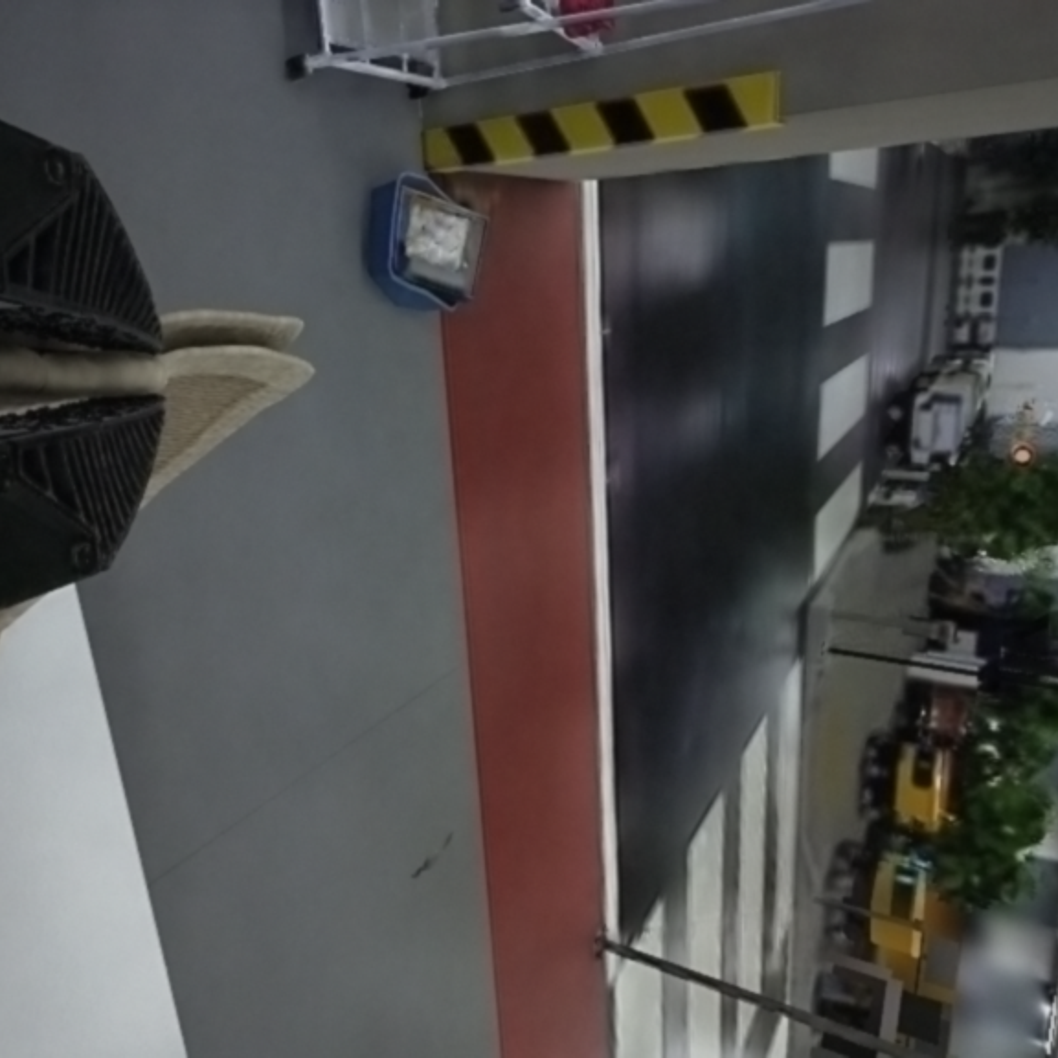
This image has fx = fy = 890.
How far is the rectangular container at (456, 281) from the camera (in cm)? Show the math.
True span: about 19.7 cm
Opposite edges: (427, 289), (445, 200)
Span in pixels = sqrt((445 - 427)^2 + (289 - 200)^2) = 91 px
Distance from the camera = focal length * true span / span in pixels = 890 * 19.7 / 91 = 192.7 cm
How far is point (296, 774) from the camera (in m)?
1.853
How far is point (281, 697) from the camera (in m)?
1.794
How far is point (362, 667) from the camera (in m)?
2.012
